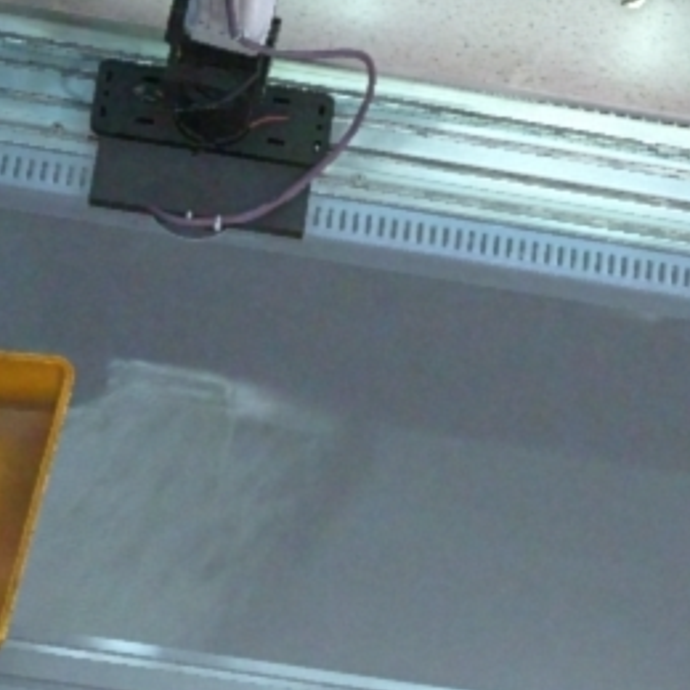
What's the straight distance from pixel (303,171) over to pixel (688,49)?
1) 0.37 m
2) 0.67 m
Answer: 1
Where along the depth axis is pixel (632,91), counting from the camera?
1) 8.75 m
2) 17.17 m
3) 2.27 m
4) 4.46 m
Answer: 3
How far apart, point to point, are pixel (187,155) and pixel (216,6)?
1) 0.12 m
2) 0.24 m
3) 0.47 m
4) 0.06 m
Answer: 2
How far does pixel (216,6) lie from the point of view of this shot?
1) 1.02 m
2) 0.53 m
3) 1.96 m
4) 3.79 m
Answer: 3
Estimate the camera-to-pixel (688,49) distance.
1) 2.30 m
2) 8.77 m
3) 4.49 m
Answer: 1
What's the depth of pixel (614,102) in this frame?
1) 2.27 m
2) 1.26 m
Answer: 1
